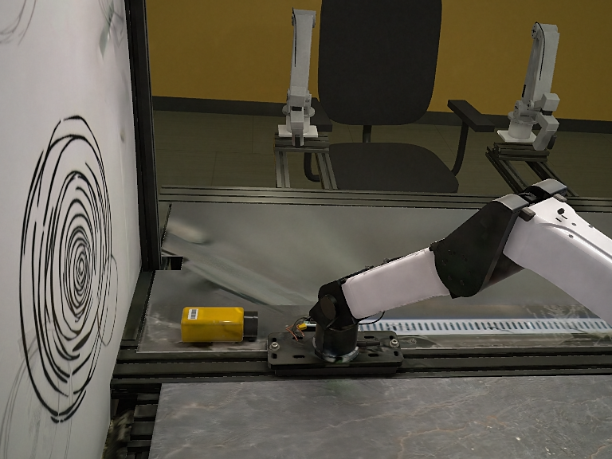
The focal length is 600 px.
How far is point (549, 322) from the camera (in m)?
1.045
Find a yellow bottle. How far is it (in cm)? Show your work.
Position in the image: (212, 320)
Endpoints: (180, 324), (242, 324)
Apparent size = 242 - 180 = 62 px
Actual size ≈ 9.0 cm
Distance = focal length * actual size / apparent size = 600 * 9.0 / 62 = 87.1 cm
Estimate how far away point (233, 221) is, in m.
1.228
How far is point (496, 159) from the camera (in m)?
1.672
